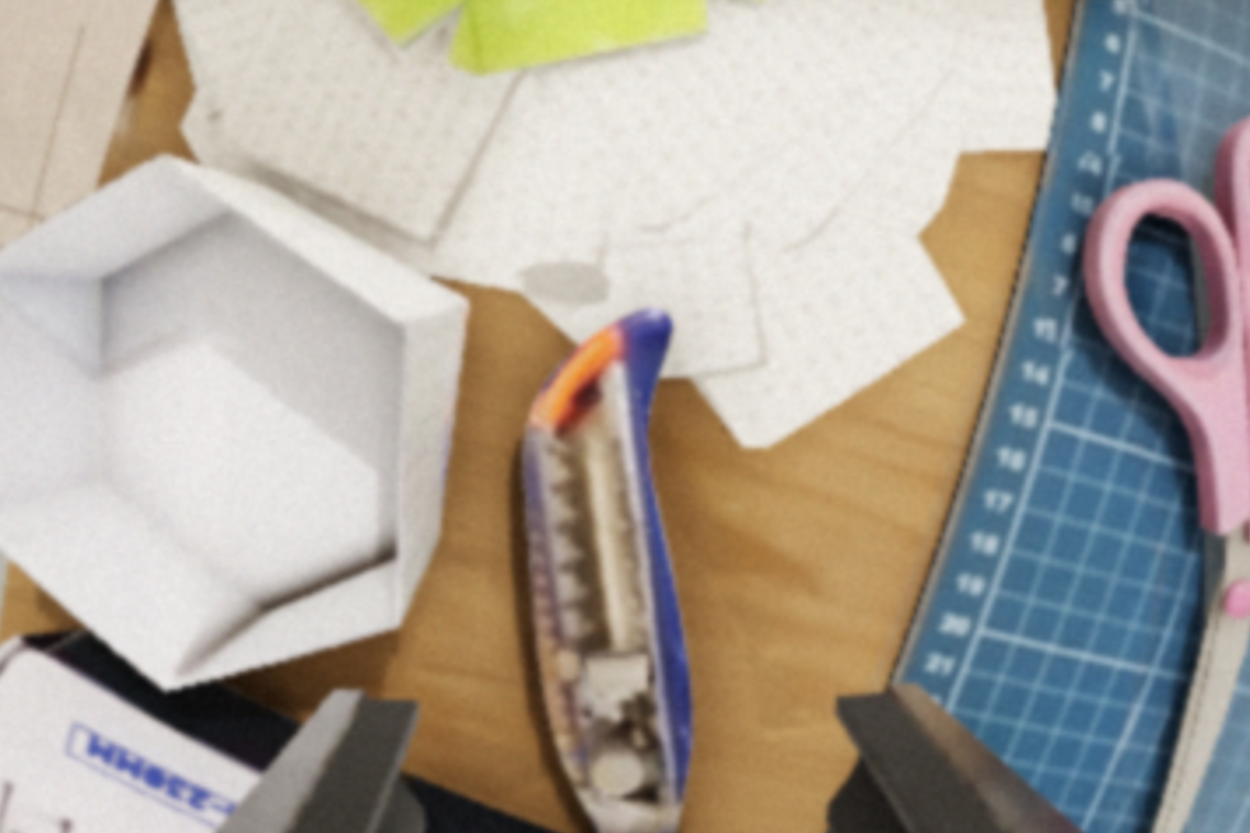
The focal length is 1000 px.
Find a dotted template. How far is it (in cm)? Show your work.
Location: (292, 29)
Opposite edges: (282, 174), (360, 7)
Span in pixels = √((360 − 282)² + (174 − 7)²) = 184 px
Physical span ≈ 4.2 cm
Distance from the camera = focal length × physical span / span in pixels = 1000 × 4.2 / 184 = 22.8 cm
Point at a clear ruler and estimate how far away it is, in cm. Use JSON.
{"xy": [1209, 26], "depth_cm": 20.4}
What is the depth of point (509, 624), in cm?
21.8
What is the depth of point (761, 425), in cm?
21.4
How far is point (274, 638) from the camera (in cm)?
18.6
